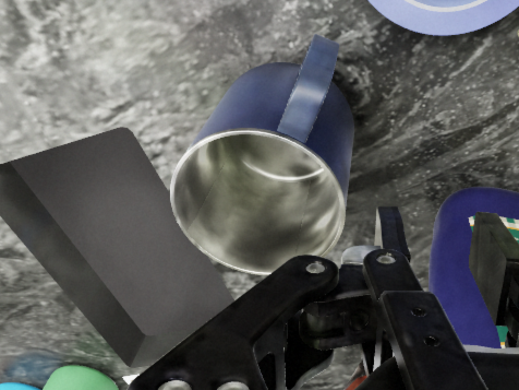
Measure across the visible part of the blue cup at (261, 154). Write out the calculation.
True size ~ 12.1 cm
Edge pixels: (249, 272), (272, 62)
Apparent size = sqrt((272 - 249)**2 + (272 - 62)**2) = 211 px
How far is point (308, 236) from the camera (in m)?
0.278
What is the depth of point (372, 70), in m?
0.296
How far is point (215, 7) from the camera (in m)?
0.284
